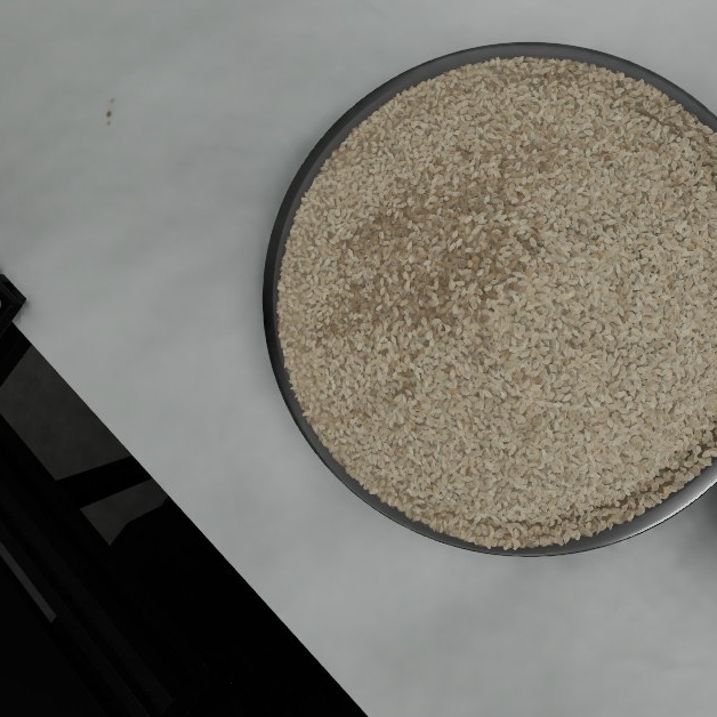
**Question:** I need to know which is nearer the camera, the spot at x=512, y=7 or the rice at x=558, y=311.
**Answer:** It looks like the rice at x=558, y=311 is nearer.

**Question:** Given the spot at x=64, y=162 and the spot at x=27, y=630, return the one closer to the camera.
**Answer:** It's the spot at x=64, y=162.

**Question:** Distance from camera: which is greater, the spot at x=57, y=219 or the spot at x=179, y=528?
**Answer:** The spot at x=179, y=528 lies farther out.

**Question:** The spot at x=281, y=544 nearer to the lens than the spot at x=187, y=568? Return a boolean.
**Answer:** true

